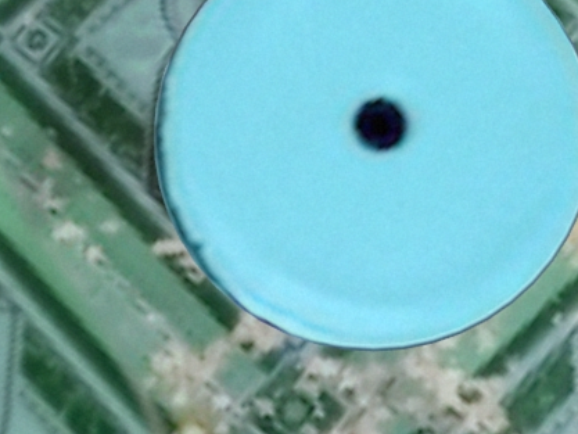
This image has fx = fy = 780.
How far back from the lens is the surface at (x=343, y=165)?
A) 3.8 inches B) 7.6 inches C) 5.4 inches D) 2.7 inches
B
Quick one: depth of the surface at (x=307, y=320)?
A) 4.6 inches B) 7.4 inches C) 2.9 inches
B
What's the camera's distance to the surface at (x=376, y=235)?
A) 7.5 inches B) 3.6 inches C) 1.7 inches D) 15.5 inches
A
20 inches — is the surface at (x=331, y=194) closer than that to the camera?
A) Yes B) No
A
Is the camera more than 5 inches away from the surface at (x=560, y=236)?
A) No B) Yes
B
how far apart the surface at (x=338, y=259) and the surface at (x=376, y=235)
0.4 inches
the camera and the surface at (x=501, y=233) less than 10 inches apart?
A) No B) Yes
B
